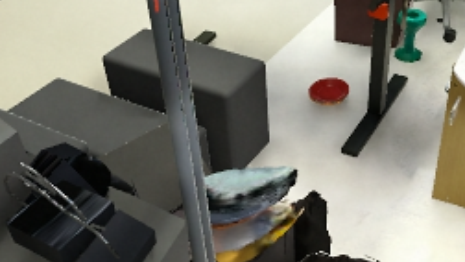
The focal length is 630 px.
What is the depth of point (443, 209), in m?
2.209
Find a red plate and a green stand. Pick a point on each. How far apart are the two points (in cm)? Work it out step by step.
Red plate: pixel (327, 89), depth ≈ 277.1 cm
Green stand: pixel (412, 23), depth ≈ 283.6 cm
Gap in the image plane ≈ 49.5 cm
Depth gap = 283.6 − 277.1 = 6.5 cm
Total distance = √(gap in the image plane² + depth gap²) = √(49.5² + 6.5²) = 49.9 cm
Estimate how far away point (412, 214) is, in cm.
219.4
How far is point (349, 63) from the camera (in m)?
2.977
